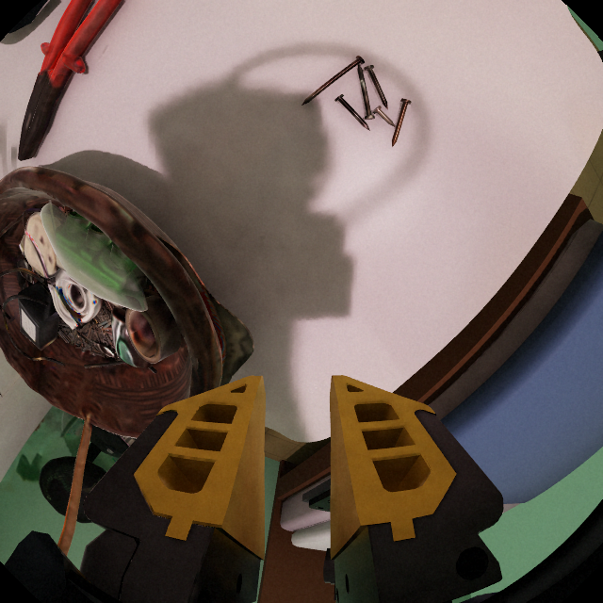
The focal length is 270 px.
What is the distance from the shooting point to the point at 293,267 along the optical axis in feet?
0.56

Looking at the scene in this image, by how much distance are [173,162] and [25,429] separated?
51.97 inches

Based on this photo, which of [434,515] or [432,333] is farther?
[432,333]

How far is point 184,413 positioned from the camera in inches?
2.48

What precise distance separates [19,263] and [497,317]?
3.218ft

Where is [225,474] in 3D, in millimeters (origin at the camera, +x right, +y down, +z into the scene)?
(-14, 32, 43)

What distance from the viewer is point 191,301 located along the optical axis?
11.1cm

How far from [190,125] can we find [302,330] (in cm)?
15.6

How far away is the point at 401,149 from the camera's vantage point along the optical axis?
0.13m

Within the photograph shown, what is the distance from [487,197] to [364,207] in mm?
83

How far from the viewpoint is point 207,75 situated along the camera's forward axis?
116 millimetres

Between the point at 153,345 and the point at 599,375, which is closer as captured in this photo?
the point at 153,345

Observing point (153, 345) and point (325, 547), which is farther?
point (325, 547)

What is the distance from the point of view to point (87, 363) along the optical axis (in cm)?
22.0

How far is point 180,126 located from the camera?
0.13 m

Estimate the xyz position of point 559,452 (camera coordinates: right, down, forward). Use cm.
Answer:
(110.1, 64.6, 66.7)

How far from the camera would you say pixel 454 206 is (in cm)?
14.3

